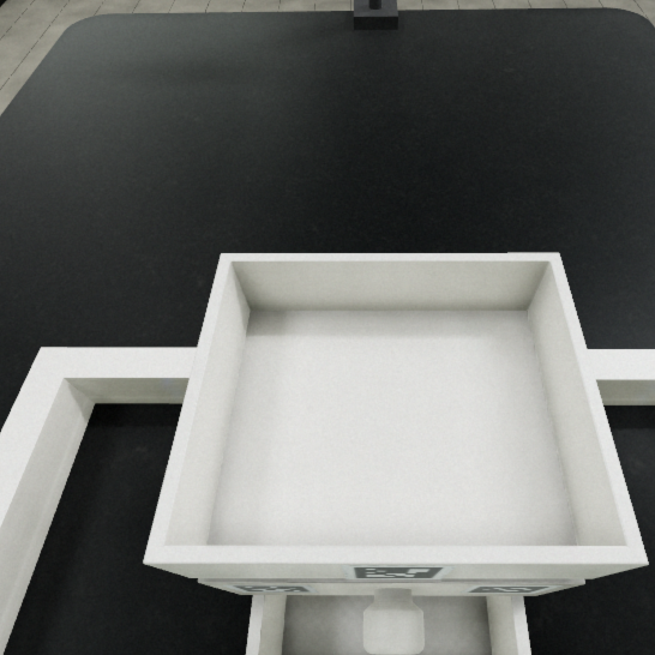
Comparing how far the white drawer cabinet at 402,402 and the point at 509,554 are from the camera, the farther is the white drawer cabinet at 402,402.
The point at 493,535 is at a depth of ten centimetres.
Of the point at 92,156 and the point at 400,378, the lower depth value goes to the point at 400,378.
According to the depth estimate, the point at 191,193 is thirty-nine centimetres from the camera.
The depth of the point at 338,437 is thirteen centimetres.
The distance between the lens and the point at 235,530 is eleven centimetres.
